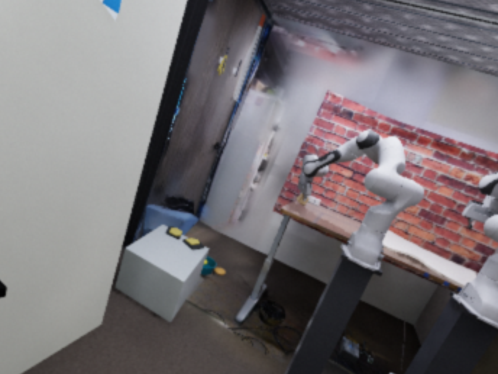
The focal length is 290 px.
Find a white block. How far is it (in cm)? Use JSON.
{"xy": [165, 267], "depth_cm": 173.4}
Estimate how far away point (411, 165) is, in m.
2.13
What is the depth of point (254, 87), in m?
3.15
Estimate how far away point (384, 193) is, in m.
1.19
